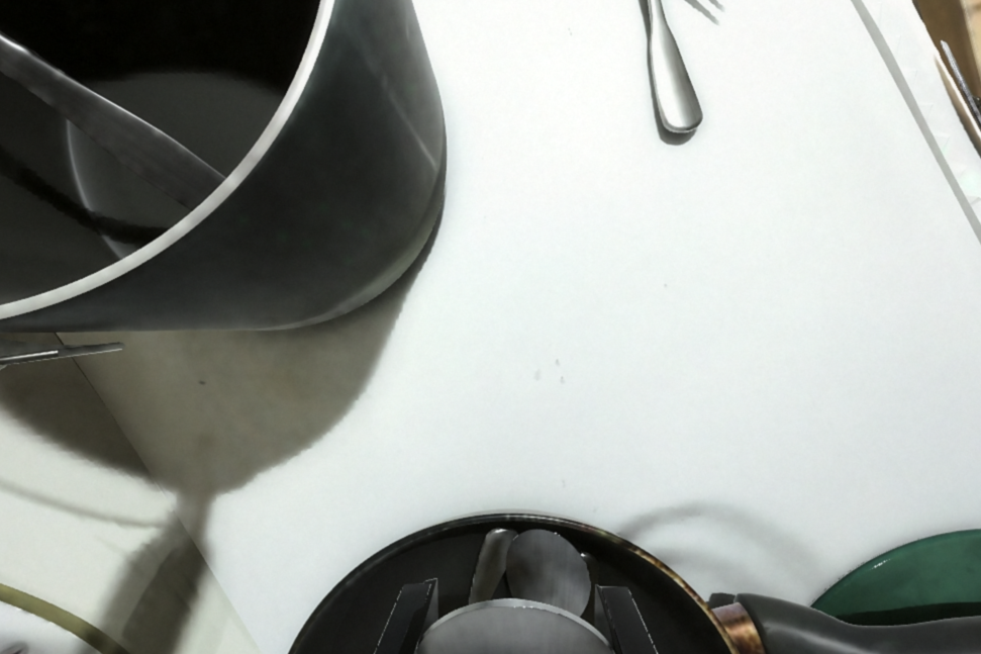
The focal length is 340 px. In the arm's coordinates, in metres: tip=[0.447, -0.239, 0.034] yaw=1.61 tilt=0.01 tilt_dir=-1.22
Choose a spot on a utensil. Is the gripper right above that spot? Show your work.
Utensil: at (157, 155)
Spot straight below the gripper: (513, 443)
Offset right in the image ≈ -0.129 m
Offset up in the image ≈ 0.123 m
Image right, in the arm's axes = (cos(yaw), sin(yaw)) = (cos(1.61), sin(1.61)) = (-0.039, 0.999)
Image up, in the arm's axes = (-sin(yaw), cos(yaw)) = (-0.999, -0.039)
Move = offset right · image right + offset up · image up = -0.129 · (-0.039, 0.999) + 0.123 · (-0.999, -0.039) = (-0.118, -0.134) m
Target = tip + move = (0.447, -0.239) + (-0.118, -0.134) = (0.329, -0.373) m
Distance to move = √((-0.118)² + (-0.134)²) = 0.179 m
Lined up (within 0.02 m)? 0.179 ≥ 0.02, so no
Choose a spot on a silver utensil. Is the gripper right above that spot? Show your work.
Silver utensil: at (685, 112)
Spot straight below the gripper: (513, 443)
Offset right in the image ≈ 0.080 m
Offset up in the image ≈ 0.159 m
Image right, in the arm's axes = (cos(yaw), sin(yaw)) = (cos(1.61), sin(1.61)) = (-0.039, 0.999)
Image up, in the arm's axes = (-sin(yaw), cos(yaw)) = (-0.999, -0.039)
Move = offset right · image right + offset up · image up = 0.080 · (-0.039, 0.999) + 0.159 · (-0.999, -0.039) = (-0.162, 0.074) m
Target = tip + move = (0.447, -0.239) + (-0.162, 0.074) = (0.285, -0.165) m
Distance to move = √((-0.162)² + 0.074²) = 0.178 m
Lined up (within 0.02 m)? 0.178 ≥ 0.02, so no
